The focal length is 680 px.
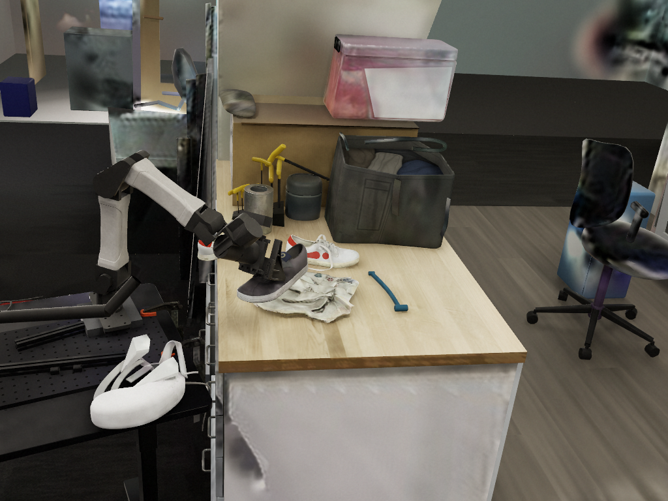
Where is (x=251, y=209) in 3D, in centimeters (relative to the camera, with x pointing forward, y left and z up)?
(229.9, 28.1, 14.1)

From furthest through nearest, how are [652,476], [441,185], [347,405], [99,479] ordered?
[652,476] → [99,479] → [441,185] → [347,405]

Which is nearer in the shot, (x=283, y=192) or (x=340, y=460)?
(x=340, y=460)

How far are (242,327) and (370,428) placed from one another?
1.480ft

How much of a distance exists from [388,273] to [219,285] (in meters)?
0.536

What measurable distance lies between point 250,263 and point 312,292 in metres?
0.331

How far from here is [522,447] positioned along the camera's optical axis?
276.4cm

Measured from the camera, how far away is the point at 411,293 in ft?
6.707

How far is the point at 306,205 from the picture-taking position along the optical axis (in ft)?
8.039

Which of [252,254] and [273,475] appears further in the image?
[273,475]

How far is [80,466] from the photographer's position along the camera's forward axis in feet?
8.188

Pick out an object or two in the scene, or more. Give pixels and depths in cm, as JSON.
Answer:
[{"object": "dark shoe", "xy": [250, 292], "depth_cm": 167.9}, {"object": "dark grey fabric bin", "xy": [400, 186], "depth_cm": 213.0}, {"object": "pink bin", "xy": [376, 82], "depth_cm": 250.2}, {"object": "headset", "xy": [109, 414], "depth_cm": 141.0}]

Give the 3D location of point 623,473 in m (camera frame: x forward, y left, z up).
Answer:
(2.669, -1.143, -0.883)

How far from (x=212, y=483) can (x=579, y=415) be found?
169.7cm

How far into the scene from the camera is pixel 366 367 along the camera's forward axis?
173.7cm

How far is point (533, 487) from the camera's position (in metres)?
2.566

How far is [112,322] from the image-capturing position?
5.687ft

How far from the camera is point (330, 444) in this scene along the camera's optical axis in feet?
6.125
